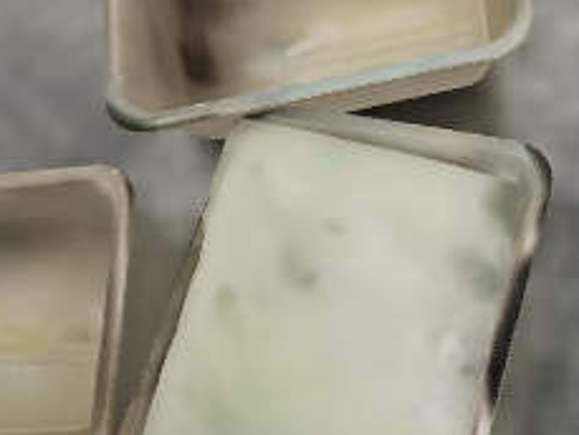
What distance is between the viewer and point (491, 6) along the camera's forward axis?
378mm

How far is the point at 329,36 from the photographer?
0.420 metres

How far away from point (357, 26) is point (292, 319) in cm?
15.6

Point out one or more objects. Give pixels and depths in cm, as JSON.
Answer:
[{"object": "white food mixture", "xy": [335, 350], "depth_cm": 32.3}]

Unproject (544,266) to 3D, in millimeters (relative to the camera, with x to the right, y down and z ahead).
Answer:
(109, 21, 367)

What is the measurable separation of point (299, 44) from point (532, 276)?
15.4 cm

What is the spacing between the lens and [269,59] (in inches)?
16.72

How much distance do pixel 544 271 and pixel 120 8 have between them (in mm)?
208

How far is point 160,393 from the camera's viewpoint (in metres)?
0.348

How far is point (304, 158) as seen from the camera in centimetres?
35.5

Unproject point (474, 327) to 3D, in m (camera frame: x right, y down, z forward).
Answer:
(0.067, 0.040, 0.316)

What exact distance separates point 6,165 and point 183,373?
157 millimetres

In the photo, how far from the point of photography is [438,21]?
0.408 m

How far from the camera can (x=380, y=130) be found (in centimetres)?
35.1

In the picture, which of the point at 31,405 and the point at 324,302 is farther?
the point at 31,405

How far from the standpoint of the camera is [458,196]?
33.8 centimetres
